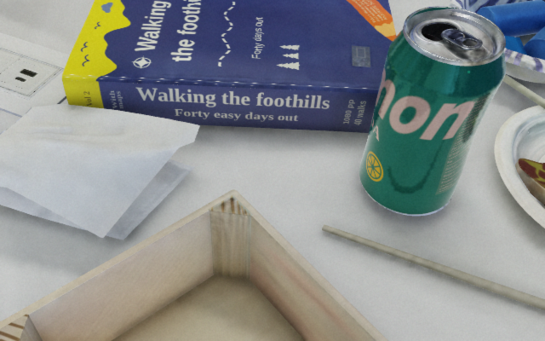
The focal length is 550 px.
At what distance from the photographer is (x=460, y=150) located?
32.4cm

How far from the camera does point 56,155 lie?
322 millimetres

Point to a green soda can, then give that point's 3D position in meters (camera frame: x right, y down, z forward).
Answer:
(439, 117), at (0.089, -0.028, 0.294)

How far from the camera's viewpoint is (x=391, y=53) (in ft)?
0.990

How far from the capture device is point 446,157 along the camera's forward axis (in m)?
0.320

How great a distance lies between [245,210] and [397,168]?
0.103 metres

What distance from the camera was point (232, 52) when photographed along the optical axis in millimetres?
404

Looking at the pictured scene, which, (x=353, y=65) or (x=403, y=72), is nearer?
(x=403, y=72)

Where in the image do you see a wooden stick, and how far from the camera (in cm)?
(519, 87), 43.4 cm

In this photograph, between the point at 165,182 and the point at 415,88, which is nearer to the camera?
the point at 415,88

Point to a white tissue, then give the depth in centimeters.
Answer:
(88, 187), 32.1 centimeters

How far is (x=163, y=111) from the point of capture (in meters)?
0.399

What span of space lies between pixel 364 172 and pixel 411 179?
0.039 metres

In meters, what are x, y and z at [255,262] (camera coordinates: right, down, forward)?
(-0.010, 0.050, 0.302)

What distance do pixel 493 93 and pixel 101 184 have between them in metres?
0.225

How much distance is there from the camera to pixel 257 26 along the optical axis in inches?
16.94

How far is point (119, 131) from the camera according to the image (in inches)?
14.81

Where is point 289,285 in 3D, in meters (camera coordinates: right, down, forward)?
(0.008, 0.058, 0.280)

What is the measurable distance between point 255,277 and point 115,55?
19.4 cm

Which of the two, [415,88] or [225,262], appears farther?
[225,262]
